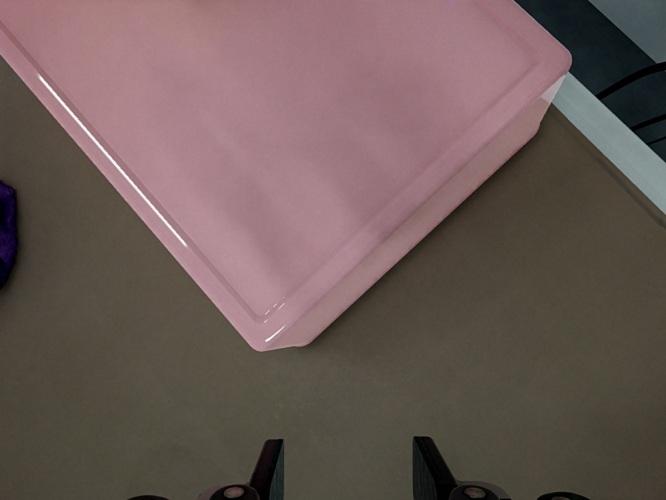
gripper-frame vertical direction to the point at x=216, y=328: up
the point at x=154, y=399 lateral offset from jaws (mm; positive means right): -141
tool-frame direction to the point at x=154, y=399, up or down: down
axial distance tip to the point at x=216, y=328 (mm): 196
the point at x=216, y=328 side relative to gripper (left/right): left
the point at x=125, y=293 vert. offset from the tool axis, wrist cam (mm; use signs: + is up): +44
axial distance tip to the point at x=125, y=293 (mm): 207
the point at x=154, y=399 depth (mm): 359
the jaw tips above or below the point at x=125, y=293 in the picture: below
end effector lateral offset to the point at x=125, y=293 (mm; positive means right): -167
